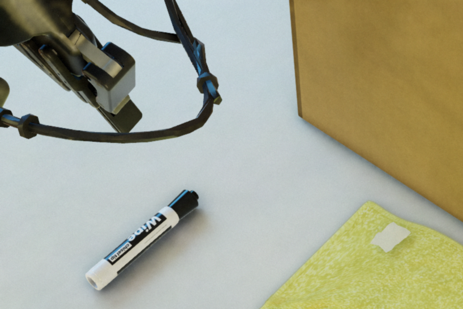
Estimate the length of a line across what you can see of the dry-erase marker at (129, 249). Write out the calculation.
Actual span ≈ 9.3 cm
Edges: (90, 283), (174, 211)
Span in pixels = √((174 - 90)² + (283 - 211)²) = 111 px
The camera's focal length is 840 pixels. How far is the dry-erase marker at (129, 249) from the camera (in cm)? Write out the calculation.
Depth = focal length · actual span / span in pixels = 840 · 9.3 / 111 = 70.4 cm
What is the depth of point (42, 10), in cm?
50.4
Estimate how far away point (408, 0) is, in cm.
60.8
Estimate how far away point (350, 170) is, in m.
0.776
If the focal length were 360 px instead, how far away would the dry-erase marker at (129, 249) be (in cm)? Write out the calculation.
Depth = focal length · actual span / span in pixels = 360 · 9.3 / 111 = 30.2 cm
